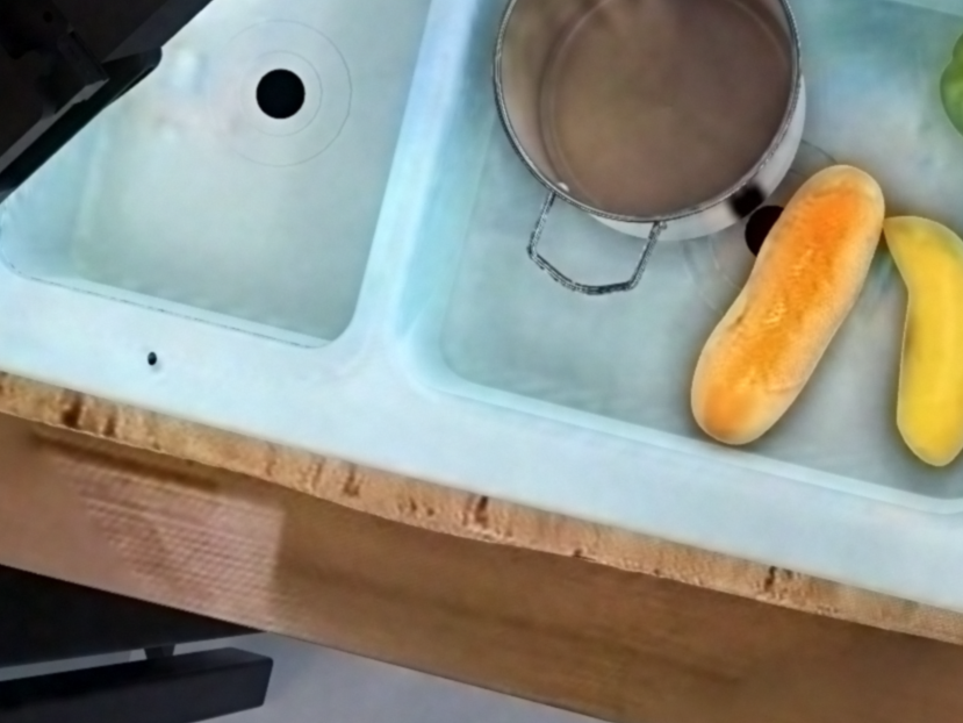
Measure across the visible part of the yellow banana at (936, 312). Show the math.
Actual span ≈ 7.8 cm
Opposite edges: (930, 220), (948, 463)
Span in the image = √((948 - 930)² + (463 - 220)²) = 244 px
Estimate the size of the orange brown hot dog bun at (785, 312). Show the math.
Actual span ≈ 9.8 cm
Opposite edges: (714, 438), (865, 173)
Span in the image = √((865 - 714)² + (438 - 173)²) = 305 px
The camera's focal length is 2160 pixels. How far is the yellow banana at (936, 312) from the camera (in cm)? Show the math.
Distance from the camera = focal length · actual span / span in the image = 2160 · 7.8 / 244 = 69.0 cm
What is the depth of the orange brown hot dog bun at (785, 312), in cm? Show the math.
Distance from the camera = focal length · actual span / span in the image = 2160 · 9.8 / 305 = 69.4 cm
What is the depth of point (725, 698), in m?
0.753
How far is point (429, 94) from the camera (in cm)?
67.0
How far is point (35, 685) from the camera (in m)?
1.163
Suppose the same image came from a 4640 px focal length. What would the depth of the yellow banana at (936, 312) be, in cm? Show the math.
Distance from the camera = focal length · actual span / span in the image = 4640 · 7.8 / 244 = 148.3 cm
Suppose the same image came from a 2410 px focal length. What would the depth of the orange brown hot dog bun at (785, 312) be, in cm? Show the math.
Distance from the camera = focal length · actual span / span in the image = 2410 · 9.8 / 305 = 77.4 cm
